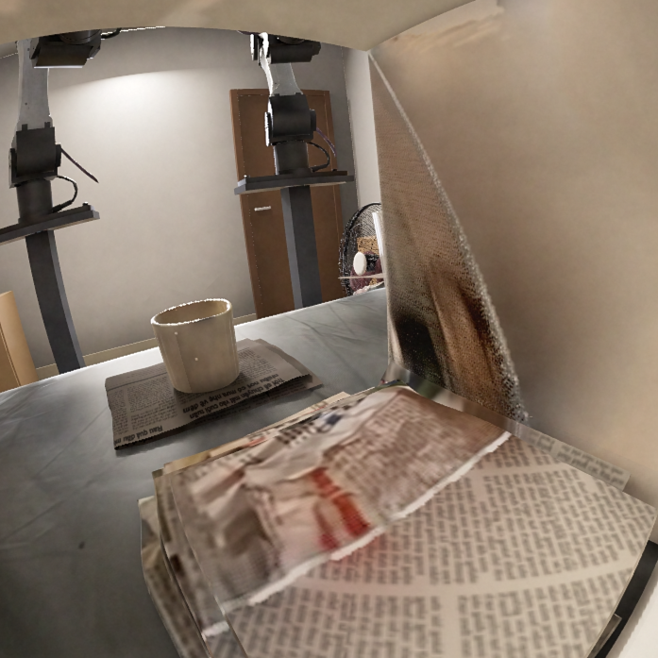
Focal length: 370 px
Of the two, pixel (179,612) and pixel (199,410), which is closest to the camera? -> Pixel (179,612).
is pixel (618,551) more distant from the lens than pixel (565,365)
Return a boolean. -> False
Check which of pixel (343,447) and pixel (249,635) is farther from the camera. -> Pixel (343,447).
So how far away from us is pixel (437,161) in this picture? -> ~185 millimeters.
